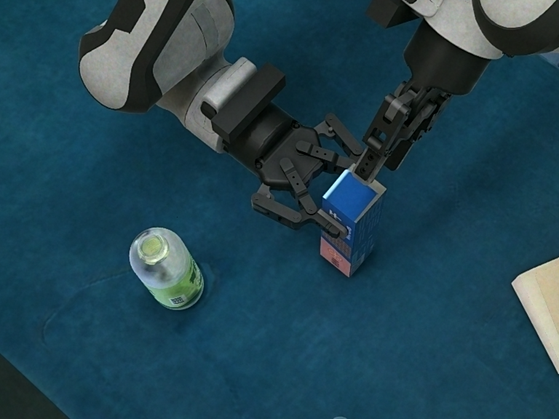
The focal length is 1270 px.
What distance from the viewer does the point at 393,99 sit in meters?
1.171

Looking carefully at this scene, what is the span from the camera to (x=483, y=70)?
3.905 ft

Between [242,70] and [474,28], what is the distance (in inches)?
11.28

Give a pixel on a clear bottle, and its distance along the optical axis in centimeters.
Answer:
[163,265], 136.1 centimeters

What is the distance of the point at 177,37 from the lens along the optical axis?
1299mm

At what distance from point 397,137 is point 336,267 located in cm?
33.4

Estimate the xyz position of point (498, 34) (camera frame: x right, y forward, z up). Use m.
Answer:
(0.176, 1.028, 0.141)

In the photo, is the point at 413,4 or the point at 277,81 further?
the point at 277,81

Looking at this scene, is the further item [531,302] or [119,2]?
[531,302]

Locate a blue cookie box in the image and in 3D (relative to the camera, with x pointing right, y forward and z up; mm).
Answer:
[358,245], at (87, 1412, -40)

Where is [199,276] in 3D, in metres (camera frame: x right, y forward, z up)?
(-0.093, 1.476, -0.078)

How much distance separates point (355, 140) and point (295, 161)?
69 millimetres

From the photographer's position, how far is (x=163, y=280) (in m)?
1.376

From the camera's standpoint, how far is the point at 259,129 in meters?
1.362

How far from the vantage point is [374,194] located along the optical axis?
4.302ft

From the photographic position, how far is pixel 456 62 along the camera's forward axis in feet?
3.831

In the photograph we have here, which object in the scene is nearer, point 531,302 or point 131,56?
point 131,56

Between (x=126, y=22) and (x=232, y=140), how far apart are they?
0.186 metres

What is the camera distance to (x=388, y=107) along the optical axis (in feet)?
3.851
